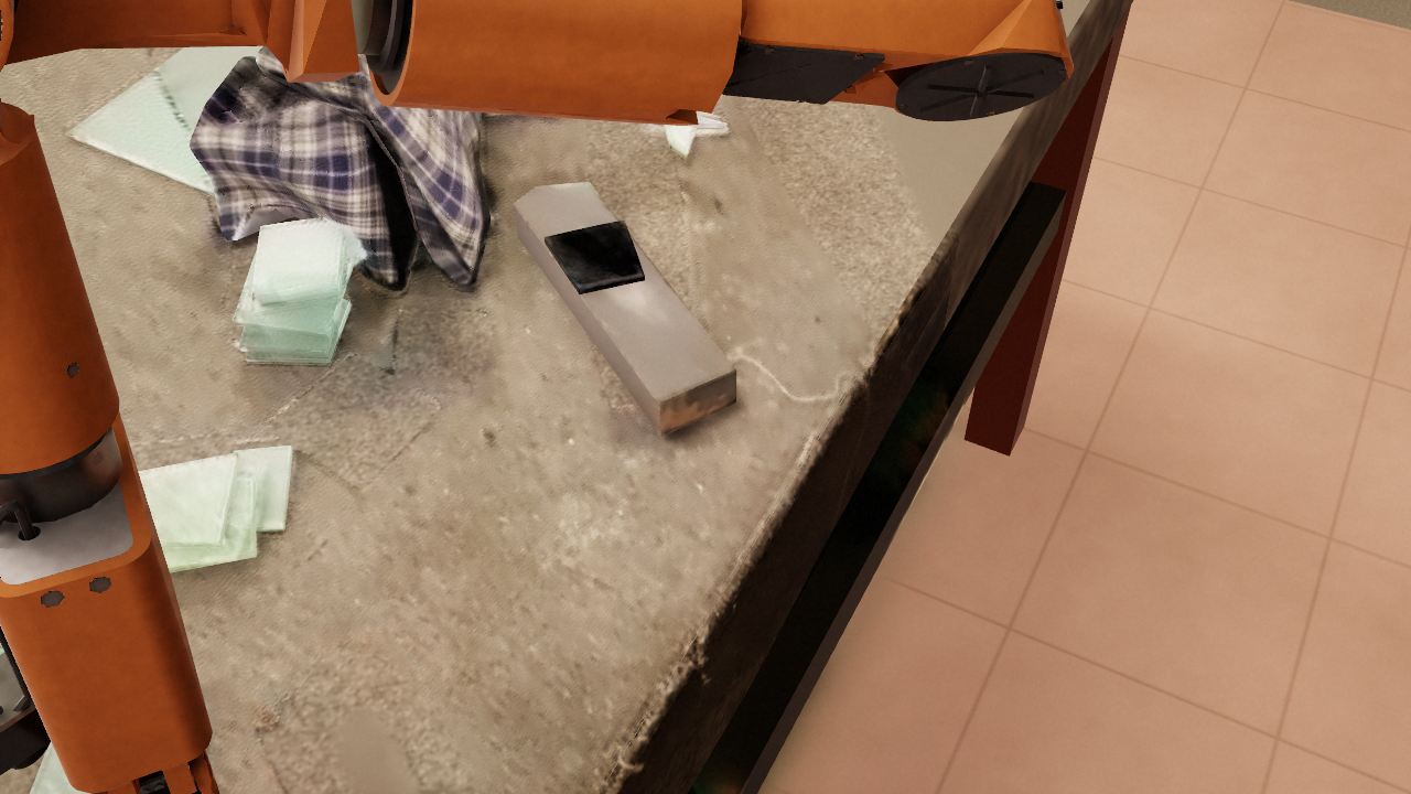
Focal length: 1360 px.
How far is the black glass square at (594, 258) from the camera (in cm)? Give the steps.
Actual size ≈ 4.5 cm
Edges: (560, 266), (636, 249)
Size in pixels = √((636 − 560)² + (266 − 249)²) = 78 px
Depth = focal length × actual size ÷ size in pixels = 1360 × 4.5 ÷ 78 = 78.5 cm
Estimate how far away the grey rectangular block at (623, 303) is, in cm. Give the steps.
Actual size ≈ 5.4 cm
Edges: (585, 331), (662, 275)
Size in pixels = √((662 − 585)² + (331 − 275)²) = 95 px
Depth = focal length × actual size ÷ size in pixels = 1360 × 5.4 ÷ 95 = 77.3 cm
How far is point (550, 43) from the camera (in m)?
0.352
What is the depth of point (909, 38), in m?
0.404
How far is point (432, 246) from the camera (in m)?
0.807
